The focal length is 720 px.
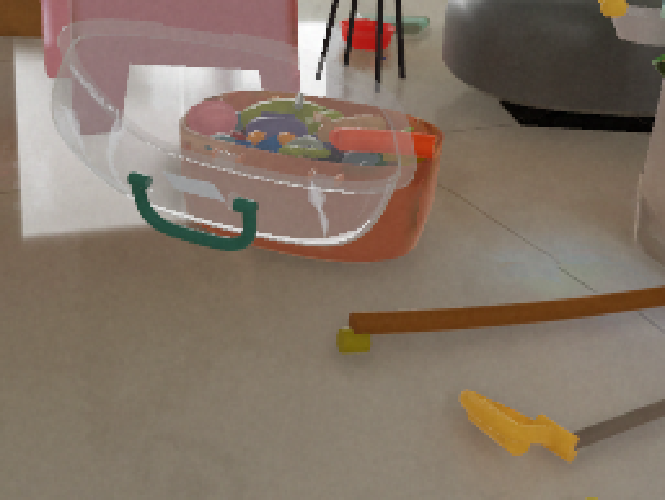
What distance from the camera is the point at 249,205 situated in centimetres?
66.5

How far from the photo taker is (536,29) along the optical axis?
1346mm

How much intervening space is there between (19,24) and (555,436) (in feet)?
5.889

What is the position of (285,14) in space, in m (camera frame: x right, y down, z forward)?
(-0.094, -0.464, 1.364)

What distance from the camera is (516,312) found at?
0.843 m

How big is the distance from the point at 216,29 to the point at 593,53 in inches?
28.53

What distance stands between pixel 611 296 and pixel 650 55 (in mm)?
682

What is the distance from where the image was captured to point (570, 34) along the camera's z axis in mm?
1333

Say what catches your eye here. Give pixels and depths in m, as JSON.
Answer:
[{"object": "long-handled toys", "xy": [508, 428], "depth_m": 0.646}, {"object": "brown stick", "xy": [614, 301], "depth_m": 0.884}, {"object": "toy box", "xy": [358, 198], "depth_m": 0.650}]

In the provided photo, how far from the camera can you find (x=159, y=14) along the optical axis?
1.245 metres

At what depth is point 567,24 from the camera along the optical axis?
1.331 meters

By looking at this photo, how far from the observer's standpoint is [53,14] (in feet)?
4.974

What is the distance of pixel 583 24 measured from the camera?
1.328m

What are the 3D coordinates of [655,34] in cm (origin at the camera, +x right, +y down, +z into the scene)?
(50.1, -33.1, 108.7)

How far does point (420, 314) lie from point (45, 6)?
117.4cm
